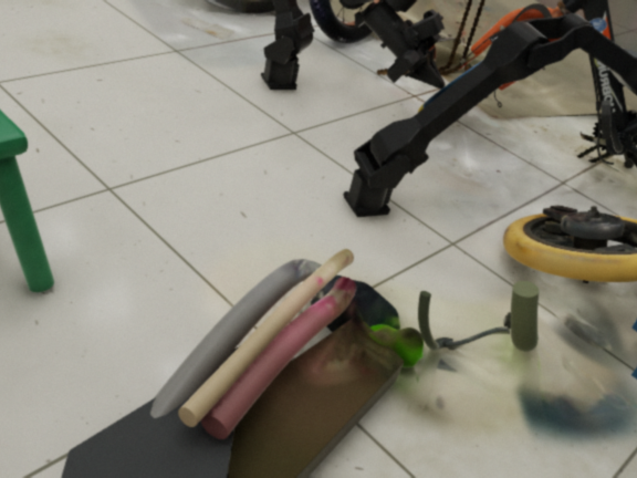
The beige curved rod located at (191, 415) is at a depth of twenty-six inches.
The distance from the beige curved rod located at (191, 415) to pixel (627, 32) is eighty-eight inches.
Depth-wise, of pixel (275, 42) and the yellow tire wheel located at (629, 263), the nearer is the yellow tire wheel located at (629, 263).
